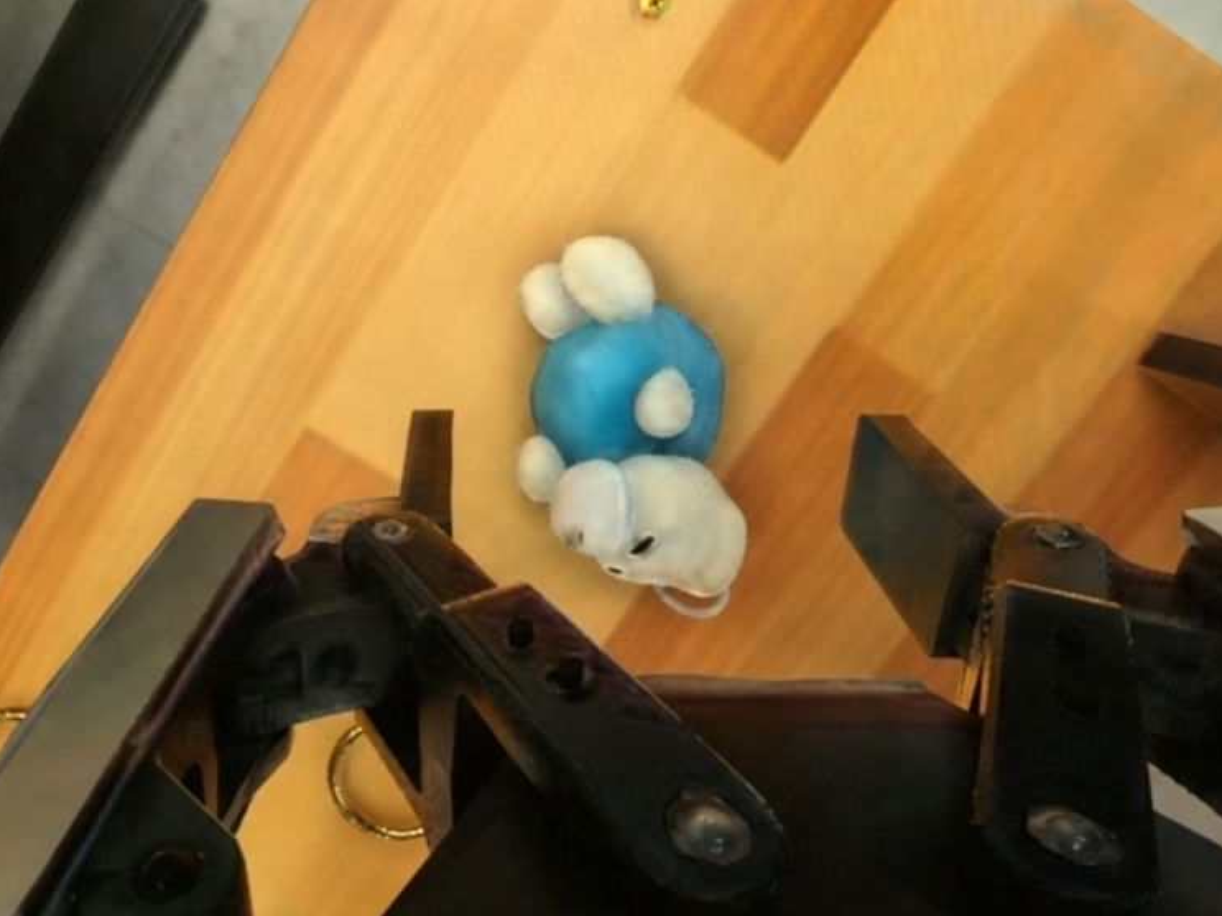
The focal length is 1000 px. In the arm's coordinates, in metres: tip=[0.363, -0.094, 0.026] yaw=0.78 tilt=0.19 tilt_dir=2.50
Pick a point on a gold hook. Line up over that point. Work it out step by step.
Gold hook: at (344, 739)
Going straight down, the gripper lands at: (619, 406)
Offset right in the image: about -0.063 m
Offset up in the image: about -0.091 m
Image right, in the arm's axes = (cos(yaw), sin(yaw)) = (cos(0.78), sin(0.78)) = (0.711, 0.703)
Image up, in the arm's axes = (-sin(yaw), cos(yaw)) = (-0.703, 0.711)
Move = offset right * image right + offset up * image up = -0.063 * (0.711, 0.703) + (-0.091) * (-0.703, 0.711) = (0.019, -0.109) m
Target = tip + move = (0.363, -0.094) + (0.019, -0.109) = (0.382, -0.203) m
Distance to move = sqrt(0.019^2 + (-0.109)^2) = 0.111 m
Already lined up (within 0.02 m)? 0.111 >= 0.02, so no
